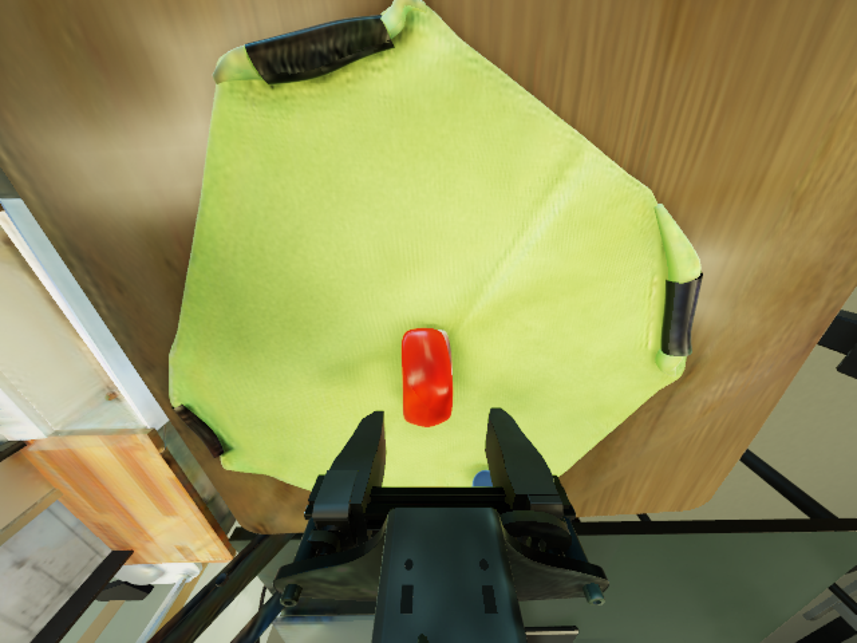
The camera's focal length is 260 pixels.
Operator: Identify the one nearer the gripper fingertips: the spot at (28,201) or the spot at (271,393). Reply in plain English.
Robot: The spot at (271,393) is the nearer one.
Operator: Is the gripper to the left of the spot at (82,129) in the image?
Robot: no
Operator: How far vertically does the spot at (82,129) sit from the gripper's forward line, in the gripper's own frame? Reply in plain English.
Robot: 135 mm up in the tool frame.
